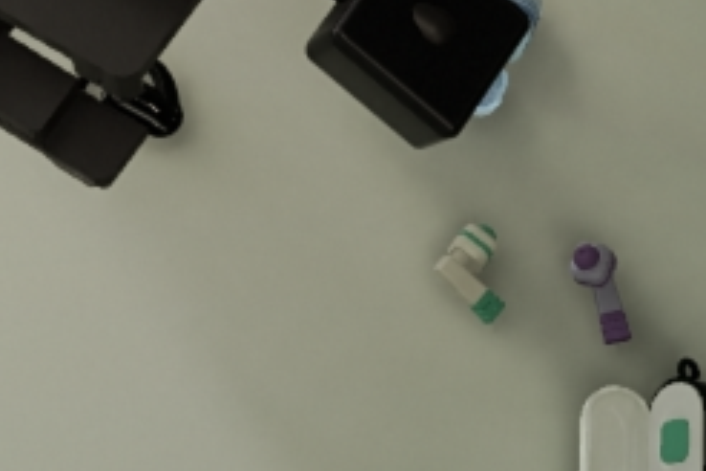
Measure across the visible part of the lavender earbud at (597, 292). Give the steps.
True span: about 3.5 cm
Opposite edges: (588, 244), (607, 344)
Span in the image = sqrt((607 - 588)^2 + (344 - 244)^2) = 102 px
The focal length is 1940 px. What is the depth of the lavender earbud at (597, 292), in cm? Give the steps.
Depth = focal length * true span / span in the image = 1940 * 3.5 / 102 = 66.6 cm
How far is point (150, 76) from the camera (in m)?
0.69
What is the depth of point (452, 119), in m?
0.48
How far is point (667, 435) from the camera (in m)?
0.62
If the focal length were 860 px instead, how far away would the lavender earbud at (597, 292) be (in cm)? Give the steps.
Depth = focal length * true span / span in the image = 860 * 3.5 / 102 = 29.5 cm
